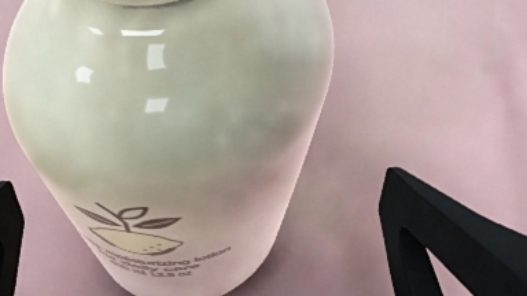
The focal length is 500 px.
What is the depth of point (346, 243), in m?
0.19
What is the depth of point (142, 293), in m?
0.16
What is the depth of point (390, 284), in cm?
17.4
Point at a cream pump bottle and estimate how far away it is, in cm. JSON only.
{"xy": [128, 139], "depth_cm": 8.3}
